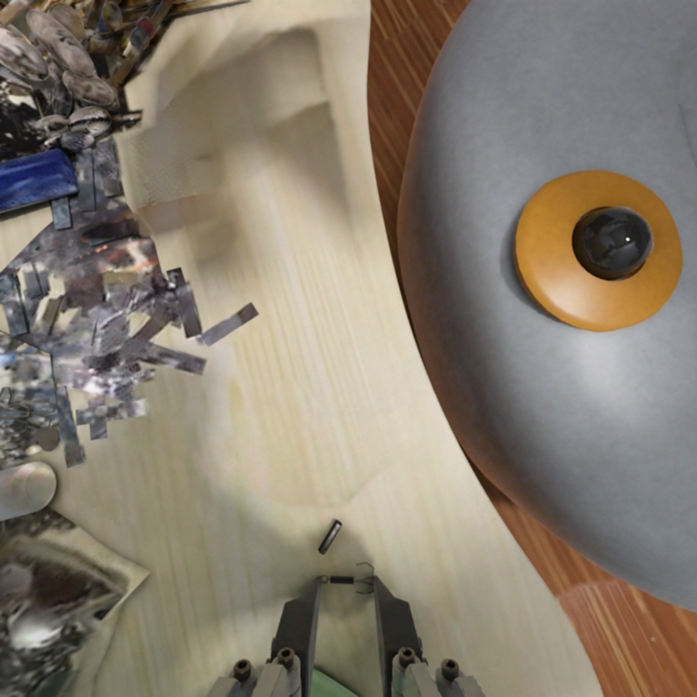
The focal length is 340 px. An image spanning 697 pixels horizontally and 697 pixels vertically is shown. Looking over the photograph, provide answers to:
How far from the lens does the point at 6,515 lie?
0.512 ft

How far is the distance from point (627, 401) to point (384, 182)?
1.373 feet

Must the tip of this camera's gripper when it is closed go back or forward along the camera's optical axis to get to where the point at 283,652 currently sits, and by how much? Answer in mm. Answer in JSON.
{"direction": "back", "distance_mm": 64}

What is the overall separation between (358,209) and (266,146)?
2.62 inches

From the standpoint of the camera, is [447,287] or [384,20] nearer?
[447,287]

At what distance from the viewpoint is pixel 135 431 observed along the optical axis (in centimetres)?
17.9

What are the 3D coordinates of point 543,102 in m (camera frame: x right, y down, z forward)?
(0.119, -0.150, 0.206)

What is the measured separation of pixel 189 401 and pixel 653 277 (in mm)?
266

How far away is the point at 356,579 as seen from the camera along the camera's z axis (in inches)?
6.68

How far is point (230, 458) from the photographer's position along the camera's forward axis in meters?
0.178

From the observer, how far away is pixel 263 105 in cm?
20.1

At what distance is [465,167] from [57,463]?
0.294 metres

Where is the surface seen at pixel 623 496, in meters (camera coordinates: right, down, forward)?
(0.157, 0.084, 0.193)

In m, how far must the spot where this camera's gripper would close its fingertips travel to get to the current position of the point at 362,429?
0.076

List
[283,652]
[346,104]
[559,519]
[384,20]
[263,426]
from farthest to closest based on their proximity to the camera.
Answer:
[384,20], [559,519], [346,104], [263,426], [283,652]

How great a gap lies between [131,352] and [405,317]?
15.1 cm

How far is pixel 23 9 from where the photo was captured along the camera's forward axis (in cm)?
16.9

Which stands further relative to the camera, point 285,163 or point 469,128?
point 469,128

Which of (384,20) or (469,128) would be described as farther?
(384,20)

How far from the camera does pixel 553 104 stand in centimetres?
20.6

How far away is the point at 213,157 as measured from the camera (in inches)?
7.75

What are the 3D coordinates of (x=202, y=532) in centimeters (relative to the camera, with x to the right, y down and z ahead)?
(-7.5, 9.5, 17.4)

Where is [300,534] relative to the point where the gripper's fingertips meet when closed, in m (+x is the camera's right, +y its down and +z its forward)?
(-0.024, -0.022, 0.002)

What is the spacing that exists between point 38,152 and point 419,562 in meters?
0.310

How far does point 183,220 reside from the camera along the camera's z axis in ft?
0.631

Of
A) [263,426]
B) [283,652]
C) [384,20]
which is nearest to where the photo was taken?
[283,652]

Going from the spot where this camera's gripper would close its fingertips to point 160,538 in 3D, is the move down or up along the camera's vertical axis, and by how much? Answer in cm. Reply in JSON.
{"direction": "up", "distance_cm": 2.1}
